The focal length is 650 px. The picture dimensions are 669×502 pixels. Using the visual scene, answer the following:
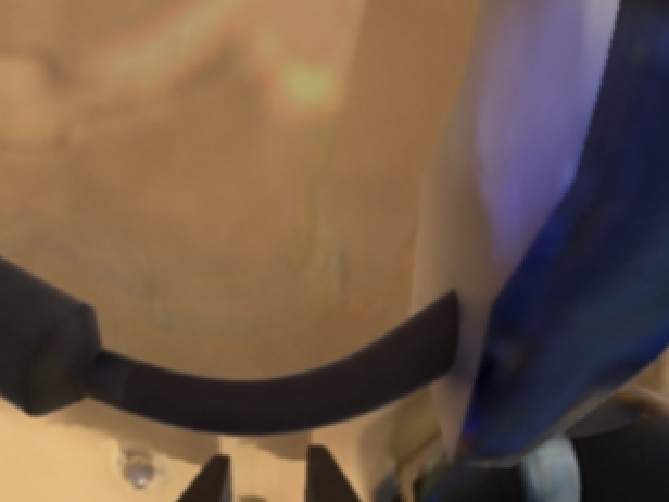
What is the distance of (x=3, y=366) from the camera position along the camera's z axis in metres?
0.059

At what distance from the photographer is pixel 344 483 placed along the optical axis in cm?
9.1

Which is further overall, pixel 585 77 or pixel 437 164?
pixel 437 164

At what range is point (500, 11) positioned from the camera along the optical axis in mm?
46

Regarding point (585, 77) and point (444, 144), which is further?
point (444, 144)

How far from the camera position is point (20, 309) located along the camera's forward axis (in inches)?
2.39

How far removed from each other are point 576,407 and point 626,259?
0.014m

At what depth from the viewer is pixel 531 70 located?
1.54 inches

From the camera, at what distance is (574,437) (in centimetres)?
10.1

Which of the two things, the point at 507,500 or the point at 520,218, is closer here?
the point at 520,218

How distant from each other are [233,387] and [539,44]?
0.137 ft

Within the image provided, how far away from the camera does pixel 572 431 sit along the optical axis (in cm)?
10.3

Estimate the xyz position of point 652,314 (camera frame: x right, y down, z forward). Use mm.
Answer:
(20, 4, 38)

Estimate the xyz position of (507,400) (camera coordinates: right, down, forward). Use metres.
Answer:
(0.012, 0.010, 0.044)

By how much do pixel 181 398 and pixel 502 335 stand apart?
3.5cm

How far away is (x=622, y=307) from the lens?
3.7 centimetres

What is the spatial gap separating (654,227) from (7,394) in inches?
2.38
